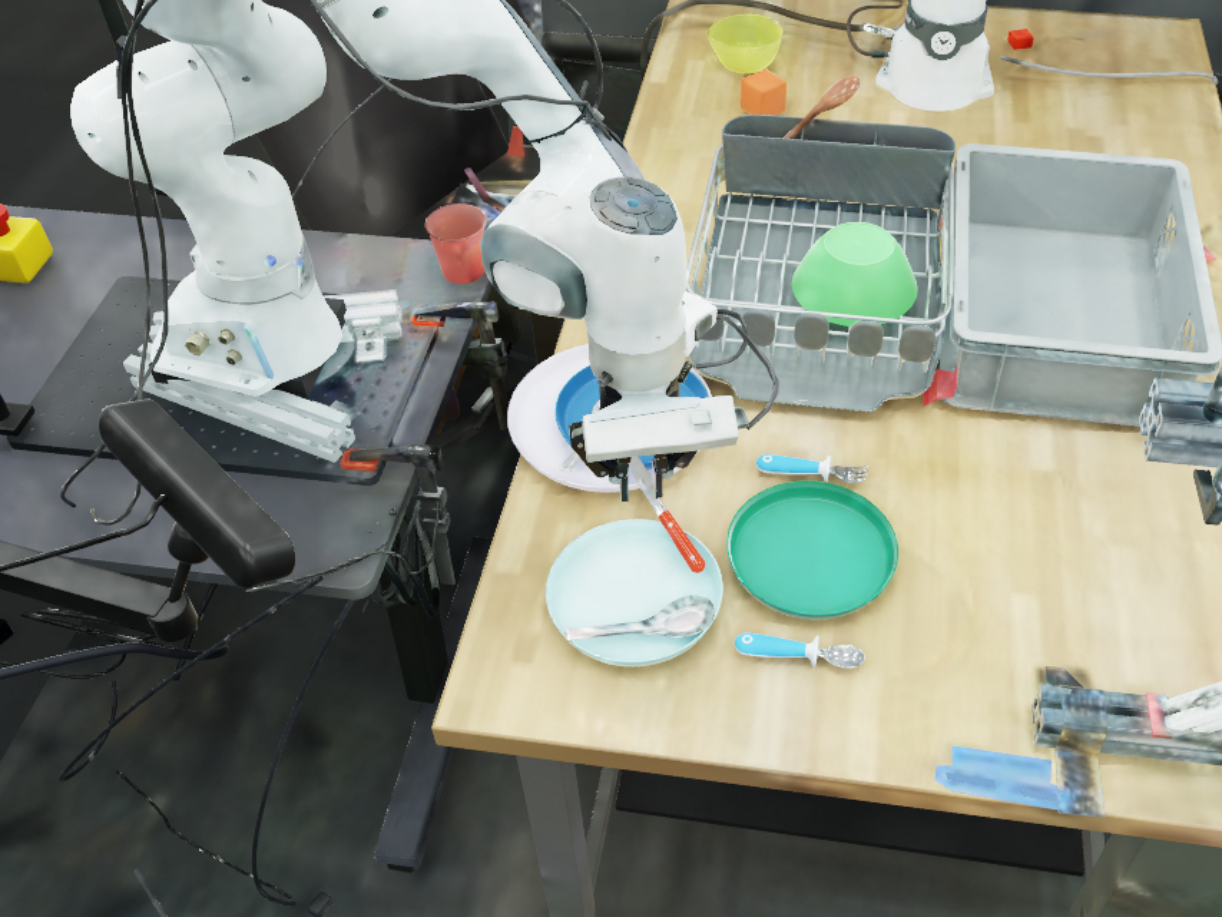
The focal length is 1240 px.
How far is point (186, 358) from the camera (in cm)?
144.7
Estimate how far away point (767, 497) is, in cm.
138.8
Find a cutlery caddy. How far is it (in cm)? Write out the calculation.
Location: (764, 149)
Edge pixels: (723, 151), (949, 169)
Apparent size = √((949 - 723)² + (169 - 151)²) = 227 px
Physical size ≈ 29.6 cm
Depth = focal length · physical size / apparent size = 1240 · 29.6 / 227 = 161.7 cm
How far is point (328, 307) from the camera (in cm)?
146.9
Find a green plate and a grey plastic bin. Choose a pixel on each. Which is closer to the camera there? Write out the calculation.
Green plate: pixel (833, 549), depth ≈ 134.8 cm
Grey plastic bin: pixel (1032, 317), depth ≈ 160.1 cm
Depths: 134.8 < 160.1
Closer: green plate
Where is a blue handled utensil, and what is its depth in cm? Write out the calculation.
Location: (808, 467)
Edge pixels: (756, 463), (868, 471)
Apparent size = √((868 - 756)² + (471 - 463)²) = 112 px
Physical size ≈ 12.8 cm
Depth = focal length · physical size / apparent size = 1240 · 12.8 / 112 = 141.7 cm
